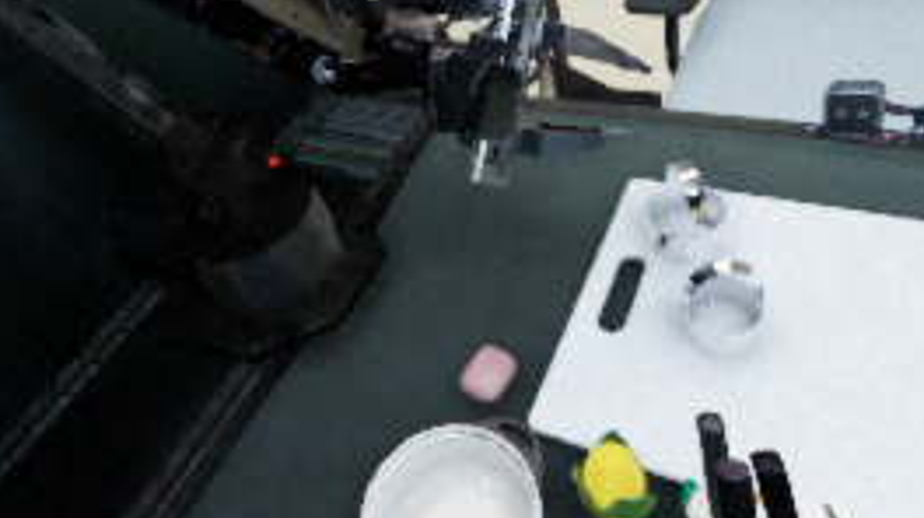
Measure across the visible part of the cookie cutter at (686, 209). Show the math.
Physical size ≈ 8.8 cm
Endpoints: (686, 161), (686, 265)
Apparent size = 265 - 161 = 104 px
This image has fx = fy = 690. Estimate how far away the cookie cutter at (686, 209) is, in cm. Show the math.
Depth = focal length · physical size / apparent size = 690 · 8.8 / 104 = 58.4 cm
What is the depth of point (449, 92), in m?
0.428
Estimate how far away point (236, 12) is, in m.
0.470
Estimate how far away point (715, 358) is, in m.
0.508
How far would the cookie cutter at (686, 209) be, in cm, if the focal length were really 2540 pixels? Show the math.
Depth = focal length · physical size / apparent size = 2540 · 8.8 / 104 = 214.9 cm
